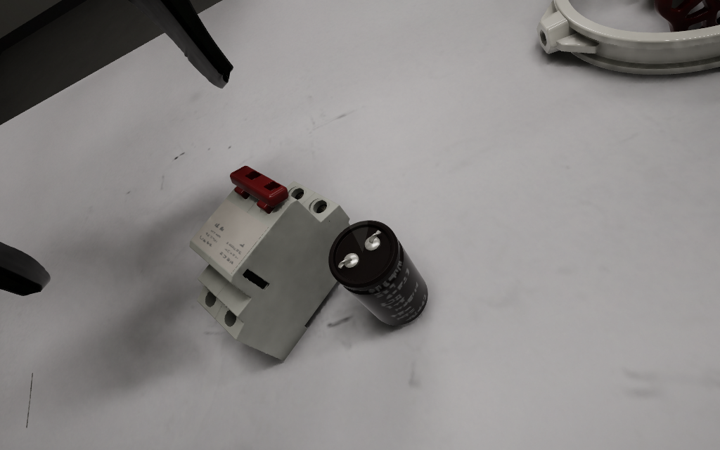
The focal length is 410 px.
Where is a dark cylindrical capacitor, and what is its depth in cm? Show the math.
Location: (396, 279)
Opposite edges: (355, 298), (404, 249)
Span in the image = sqrt((404 - 355)**2 + (298 - 249)**2) = 69 px
Actual span ~ 2.7 cm
Distance from the camera = focal length * actual span / span in the image = 410 * 2.7 / 69 = 16.0 cm
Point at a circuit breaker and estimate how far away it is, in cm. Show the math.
Location: (283, 249)
Opposite edges: (223, 327), (307, 187)
Span in the image = sqrt((307 - 223)**2 + (327 - 187)**2) = 163 px
Actual span ~ 7.3 cm
Distance from the camera = focal length * actual span / span in the image = 410 * 7.3 / 163 = 18.4 cm
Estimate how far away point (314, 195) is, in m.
0.19
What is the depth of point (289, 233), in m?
0.17
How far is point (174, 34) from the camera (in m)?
0.17
